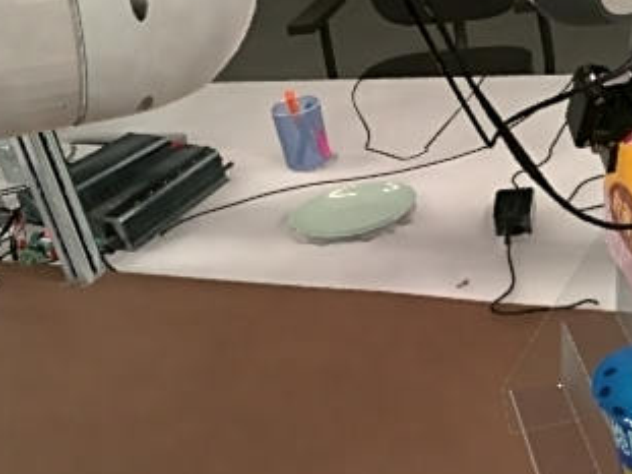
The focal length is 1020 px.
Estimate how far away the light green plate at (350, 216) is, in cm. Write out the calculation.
Real span ≈ 18.9 cm
Edges: (289, 222), (416, 197)
Apparent span = √((416 - 289)² + (222 - 197)²) = 129 px
Depth = focal length · real span / apparent span = 1020 · 18.9 / 129 = 149.4 cm
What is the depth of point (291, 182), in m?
1.653
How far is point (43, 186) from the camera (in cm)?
138.3
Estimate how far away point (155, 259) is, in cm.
149.9
